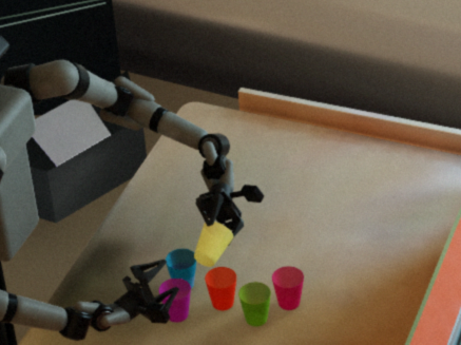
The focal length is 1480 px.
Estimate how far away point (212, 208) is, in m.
3.562
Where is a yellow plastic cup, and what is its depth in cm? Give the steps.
Location: (217, 243)
Edge pixels: (206, 265), (220, 223)
Size in the image = √((220 − 206)² + (265 − 223)²) = 44 px
True size ≈ 10.3 cm
Depth = focal length × true size ÷ size in the image = 1480 × 10.3 ÷ 44 = 346.5 cm
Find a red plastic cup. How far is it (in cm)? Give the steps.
Location: (218, 281)
Edge pixels: (220, 266), (220, 310)
Size in the image = 310 − 266 = 44 px
True size ≈ 10.4 cm
Depth = focal length × true size ÷ size in the image = 1480 × 10.4 ÷ 44 = 349.8 cm
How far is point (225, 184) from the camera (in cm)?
359.1
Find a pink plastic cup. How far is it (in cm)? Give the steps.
Location: (287, 275)
Edge pixels: (287, 266), (287, 310)
Size in the image = 310 − 266 = 44 px
True size ≈ 10.6 cm
Depth = focal length × true size ÷ size in the image = 1480 × 10.6 ÷ 44 = 356.5 cm
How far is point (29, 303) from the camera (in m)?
3.200
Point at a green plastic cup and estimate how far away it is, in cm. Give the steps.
Location: (252, 295)
Edge pixels: (251, 282), (263, 324)
Size in the image = √((263 − 251)² + (324 − 282)²) = 44 px
True size ≈ 10.4 cm
Depth = focal length × true size ÷ size in the image = 1480 × 10.4 ÷ 44 = 349.8 cm
